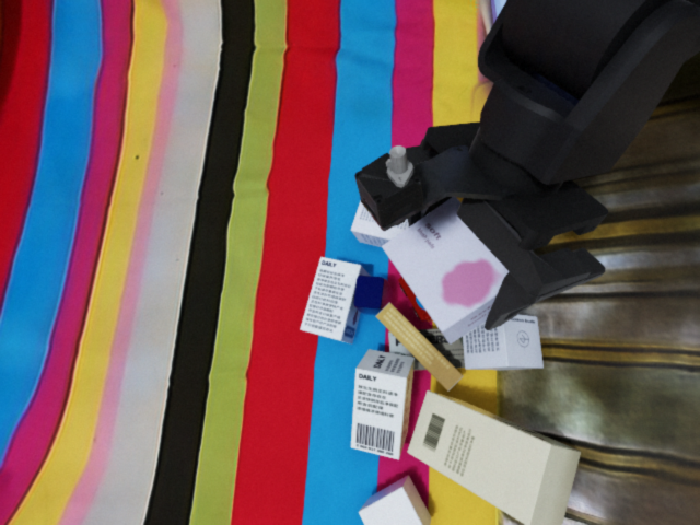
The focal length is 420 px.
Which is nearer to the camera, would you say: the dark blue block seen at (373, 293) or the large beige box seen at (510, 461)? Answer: the large beige box
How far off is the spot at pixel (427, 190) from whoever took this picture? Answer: roughly 218 mm
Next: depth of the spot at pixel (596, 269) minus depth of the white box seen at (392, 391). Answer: roughly -67 mm
